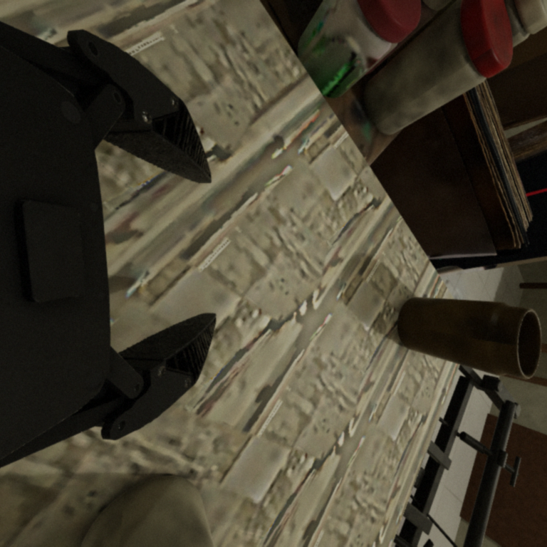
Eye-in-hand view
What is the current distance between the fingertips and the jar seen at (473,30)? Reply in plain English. The gap is 0.363 metres.
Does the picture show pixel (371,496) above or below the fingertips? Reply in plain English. In the picture, pixel (371,496) is below the fingertips.
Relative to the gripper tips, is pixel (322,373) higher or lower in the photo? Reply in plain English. Pixel (322,373) is lower in the photo.
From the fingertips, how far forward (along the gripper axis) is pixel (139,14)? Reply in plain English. Close to 0.023 metres.
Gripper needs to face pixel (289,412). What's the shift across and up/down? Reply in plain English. Shift 0.043 metres right and 0.182 metres down.
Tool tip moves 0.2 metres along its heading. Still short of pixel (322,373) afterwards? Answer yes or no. no
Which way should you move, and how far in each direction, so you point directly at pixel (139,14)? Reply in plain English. About 0.072 metres left and 0.194 metres up.
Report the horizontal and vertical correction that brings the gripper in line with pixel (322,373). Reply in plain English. 0.078 metres right and 0.151 metres down should do it.
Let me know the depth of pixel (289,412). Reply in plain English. About 0.279 metres.
